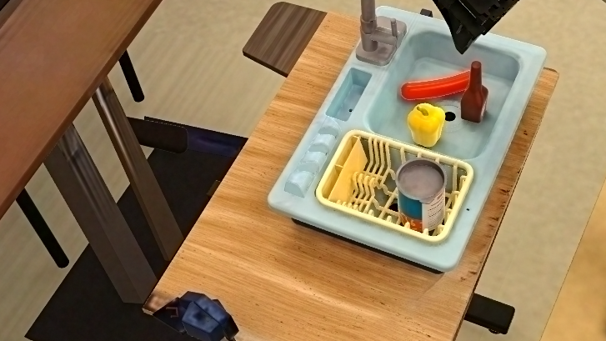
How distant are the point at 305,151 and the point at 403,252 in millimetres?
209

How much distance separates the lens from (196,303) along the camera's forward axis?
46.73 inches

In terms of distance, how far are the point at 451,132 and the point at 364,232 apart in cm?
23.9

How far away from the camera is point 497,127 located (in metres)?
1.28

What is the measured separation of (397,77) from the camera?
1387 millimetres

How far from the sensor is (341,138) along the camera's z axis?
4.261 feet

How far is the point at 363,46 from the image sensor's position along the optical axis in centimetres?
136.9

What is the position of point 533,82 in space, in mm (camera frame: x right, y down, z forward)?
(327, -125, 1321)

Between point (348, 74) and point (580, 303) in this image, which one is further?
point (348, 74)

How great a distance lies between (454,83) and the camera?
54.07 inches

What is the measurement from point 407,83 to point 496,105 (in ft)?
0.44

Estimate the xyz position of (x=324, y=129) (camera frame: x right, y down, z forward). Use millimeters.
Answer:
(30, -56, 1290)

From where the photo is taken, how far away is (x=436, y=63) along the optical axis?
1.43 meters

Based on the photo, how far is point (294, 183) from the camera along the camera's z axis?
124.2cm

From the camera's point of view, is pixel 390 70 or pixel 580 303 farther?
pixel 390 70

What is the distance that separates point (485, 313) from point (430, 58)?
2.250ft
